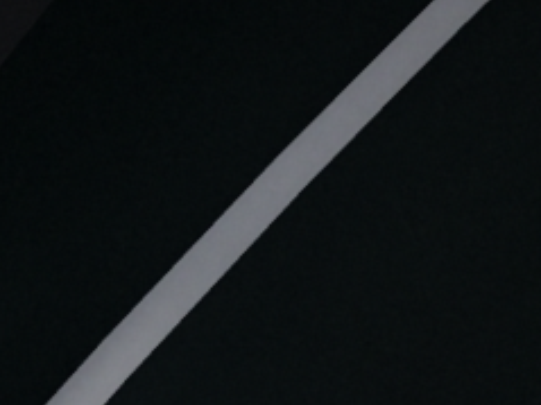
The depth of point column 401, row 32 is 14.3 inches.
The depth of point column 268, row 220 is 13.5 inches.
The depth of point column 372, row 116 is 14.0 inches.
The depth of point column 483, row 1 is 14.6 inches.
The depth of point column 159, row 320 is 13.0 inches.
The depth of point column 112, row 349 is 12.8 inches.
The distance from the camera to point column 146, row 333 is 12.9 inches.
